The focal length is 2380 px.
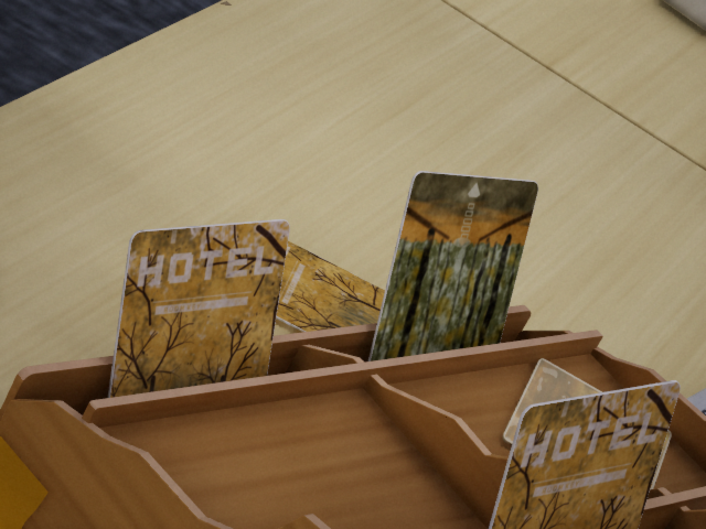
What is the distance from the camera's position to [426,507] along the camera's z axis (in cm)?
58.9

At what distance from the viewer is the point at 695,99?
1.027 metres

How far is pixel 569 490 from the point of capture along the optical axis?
0.512 metres

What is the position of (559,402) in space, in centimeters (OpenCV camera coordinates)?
(4.3, 2.9, 49.6)

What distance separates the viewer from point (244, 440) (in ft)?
1.899

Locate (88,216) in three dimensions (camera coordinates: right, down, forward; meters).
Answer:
(-0.082, -0.015, 0.739)

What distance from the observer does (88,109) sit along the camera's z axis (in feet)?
2.599

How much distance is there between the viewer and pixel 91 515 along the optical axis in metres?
0.553

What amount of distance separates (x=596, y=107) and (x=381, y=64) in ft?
0.346

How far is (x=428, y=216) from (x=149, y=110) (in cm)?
18.5

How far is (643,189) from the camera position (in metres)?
0.931

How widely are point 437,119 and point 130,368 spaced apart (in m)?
0.332

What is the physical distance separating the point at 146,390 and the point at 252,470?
0.042 metres

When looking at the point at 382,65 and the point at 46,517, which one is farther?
the point at 382,65

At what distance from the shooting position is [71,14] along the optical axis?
248.2 centimetres

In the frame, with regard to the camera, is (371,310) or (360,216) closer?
(371,310)

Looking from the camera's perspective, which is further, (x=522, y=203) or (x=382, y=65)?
(x=382, y=65)
